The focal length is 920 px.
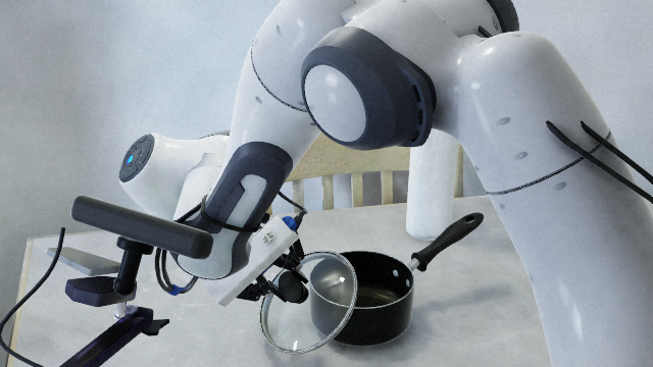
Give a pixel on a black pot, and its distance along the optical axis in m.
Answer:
(384, 286), 1.512 m

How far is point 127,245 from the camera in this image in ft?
3.177

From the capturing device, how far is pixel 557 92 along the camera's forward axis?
0.696 m

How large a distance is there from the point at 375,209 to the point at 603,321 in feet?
3.591

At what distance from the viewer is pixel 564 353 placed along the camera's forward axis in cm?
71.5

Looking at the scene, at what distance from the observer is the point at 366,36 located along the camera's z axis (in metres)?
0.726

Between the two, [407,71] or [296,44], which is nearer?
[407,71]

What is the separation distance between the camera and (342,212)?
1773mm

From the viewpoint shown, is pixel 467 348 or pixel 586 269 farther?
pixel 467 348

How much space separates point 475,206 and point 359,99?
1116 millimetres

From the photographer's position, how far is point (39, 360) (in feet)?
4.489

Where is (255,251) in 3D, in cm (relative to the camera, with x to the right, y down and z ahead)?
(-9.1, 8.7, 117.4)

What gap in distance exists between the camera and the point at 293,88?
0.862 metres

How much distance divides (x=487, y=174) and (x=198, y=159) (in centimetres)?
45.8

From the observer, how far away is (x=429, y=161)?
1603mm

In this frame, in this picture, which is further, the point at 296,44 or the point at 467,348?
the point at 467,348

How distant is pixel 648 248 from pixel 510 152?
0.132 m

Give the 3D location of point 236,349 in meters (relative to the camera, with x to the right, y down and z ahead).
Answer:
(-0.137, 0.252, 1.393)
